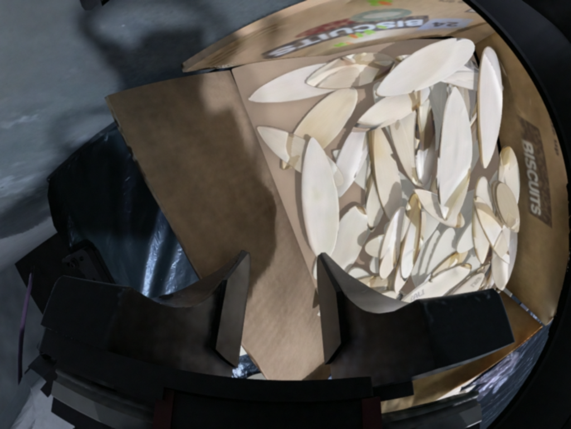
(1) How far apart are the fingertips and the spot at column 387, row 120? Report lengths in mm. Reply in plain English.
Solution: Estimated at 133 mm.
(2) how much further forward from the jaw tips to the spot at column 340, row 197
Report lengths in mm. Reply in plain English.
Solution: The spot at column 340, row 197: 77 mm.
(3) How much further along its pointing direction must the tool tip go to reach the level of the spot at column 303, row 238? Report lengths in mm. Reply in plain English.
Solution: About 57 mm along the axis.
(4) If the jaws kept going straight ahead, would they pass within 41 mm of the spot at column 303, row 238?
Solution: No
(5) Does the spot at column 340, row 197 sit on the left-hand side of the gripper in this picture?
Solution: No
